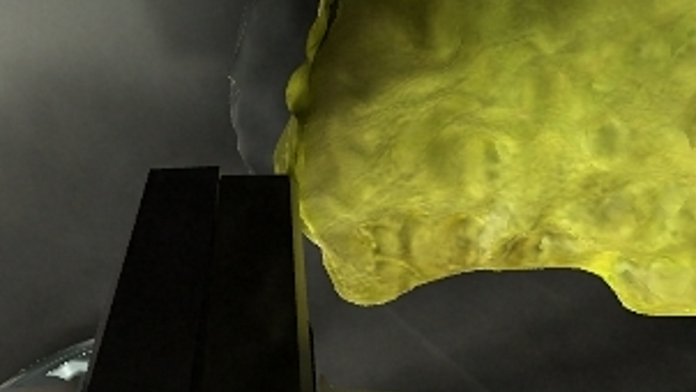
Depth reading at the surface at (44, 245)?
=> 13.6 cm
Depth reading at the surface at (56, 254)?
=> 13.8 cm
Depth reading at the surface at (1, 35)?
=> 10.9 cm
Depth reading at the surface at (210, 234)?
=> 7.6 cm
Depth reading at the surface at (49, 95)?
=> 11.6 cm
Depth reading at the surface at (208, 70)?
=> 11.6 cm
